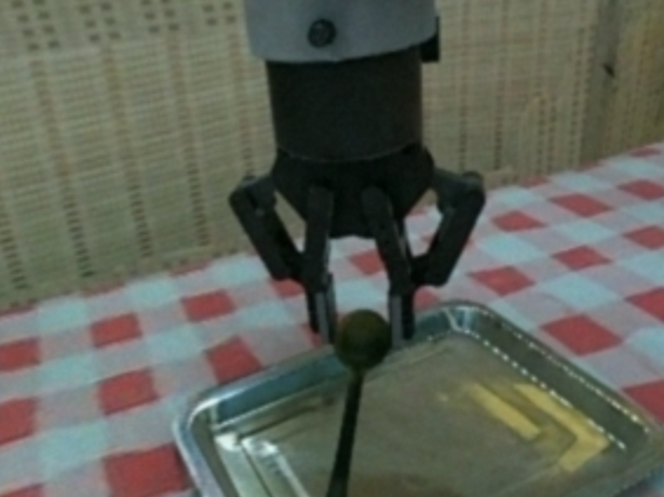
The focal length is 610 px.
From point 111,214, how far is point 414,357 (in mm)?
493

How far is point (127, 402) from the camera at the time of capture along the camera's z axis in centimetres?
44.3

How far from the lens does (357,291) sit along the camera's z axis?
22.07 inches

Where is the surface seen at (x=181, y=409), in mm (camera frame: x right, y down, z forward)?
(-105, 105, 412)

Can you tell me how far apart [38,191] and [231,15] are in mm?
334

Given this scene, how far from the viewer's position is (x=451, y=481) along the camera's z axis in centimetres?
38.1

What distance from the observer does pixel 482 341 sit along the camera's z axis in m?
0.494

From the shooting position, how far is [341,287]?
56.8 centimetres

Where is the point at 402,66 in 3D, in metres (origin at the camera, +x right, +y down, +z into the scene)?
(0.028, -0.082, 0.270)

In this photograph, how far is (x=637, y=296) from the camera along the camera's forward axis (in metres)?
0.541

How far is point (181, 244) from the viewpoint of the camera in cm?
84.6

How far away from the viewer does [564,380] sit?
0.440 metres
